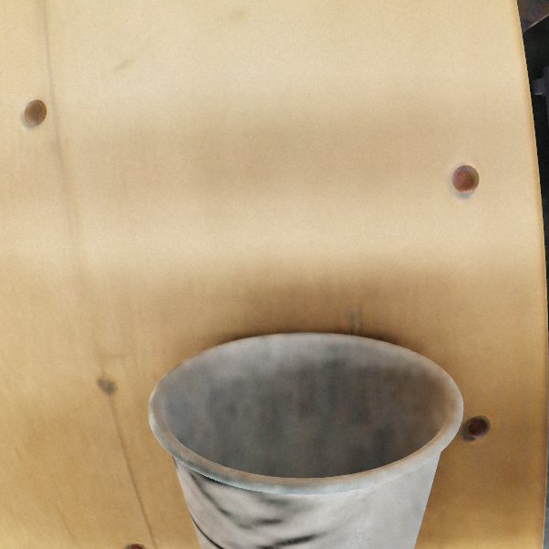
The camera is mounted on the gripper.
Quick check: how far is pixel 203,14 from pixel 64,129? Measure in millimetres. approx. 55 mm
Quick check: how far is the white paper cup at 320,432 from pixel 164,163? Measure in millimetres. approx. 95 mm
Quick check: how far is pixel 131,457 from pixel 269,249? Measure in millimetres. approx. 87 mm
